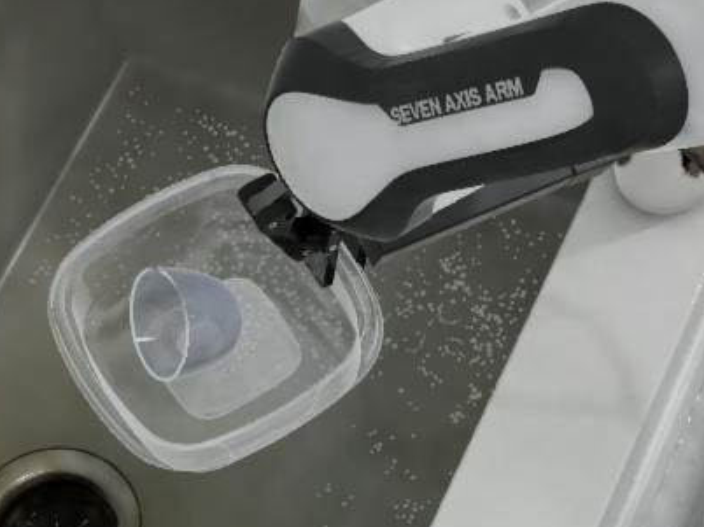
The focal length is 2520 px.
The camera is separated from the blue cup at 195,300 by 1.4 meters.
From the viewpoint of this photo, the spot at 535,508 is 1.4 meters away.
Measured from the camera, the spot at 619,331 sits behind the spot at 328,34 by 0.3 meters.
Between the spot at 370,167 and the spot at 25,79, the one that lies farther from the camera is the spot at 25,79.
